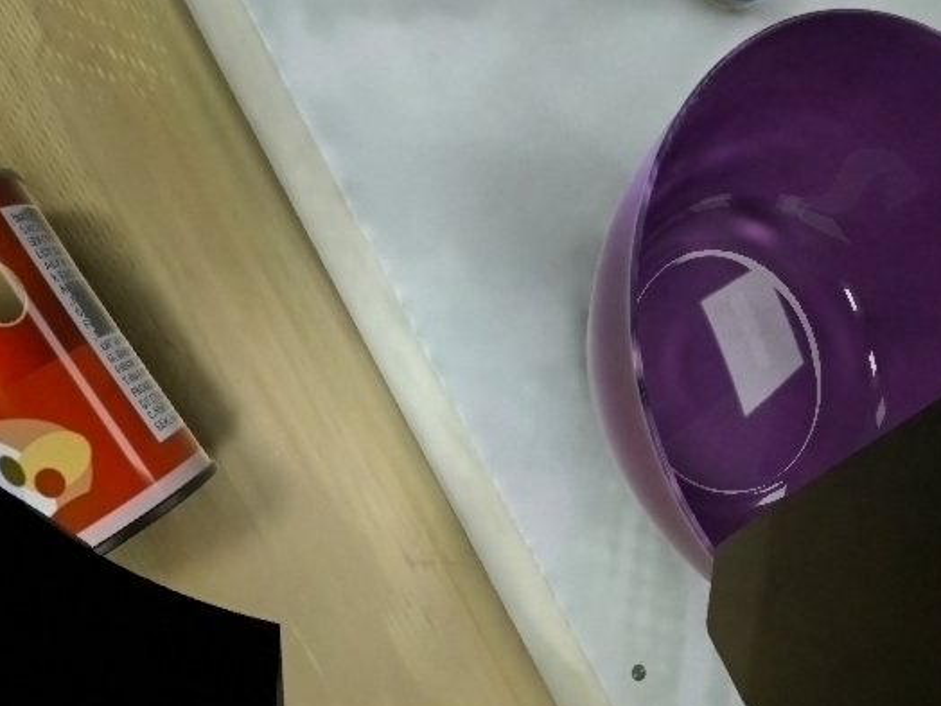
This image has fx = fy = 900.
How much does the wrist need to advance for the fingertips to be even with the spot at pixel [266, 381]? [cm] 15.2 cm forward.
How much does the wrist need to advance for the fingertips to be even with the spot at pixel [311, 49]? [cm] 15.7 cm forward.
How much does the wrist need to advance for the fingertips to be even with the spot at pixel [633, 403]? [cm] 8.3 cm forward.
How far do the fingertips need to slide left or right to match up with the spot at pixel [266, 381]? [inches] Maybe 1.7 in left.
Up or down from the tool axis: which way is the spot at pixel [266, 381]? You'd move down.
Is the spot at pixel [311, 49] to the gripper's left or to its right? My answer: left.
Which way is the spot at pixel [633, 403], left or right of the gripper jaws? Pretty sure it's right.
